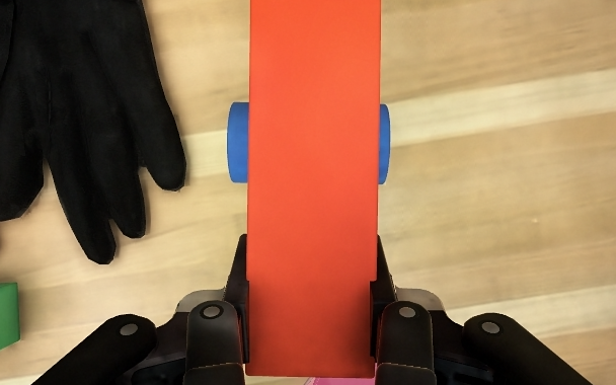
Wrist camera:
* **measured distance the black glove at pixel (x=94, y=150) to the point at (x=321, y=217):** 202 mm
* **camera depth of the point at (x=108, y=124):** 289 mm
* **depth to the point at (x=515, y=102):** 304 mm
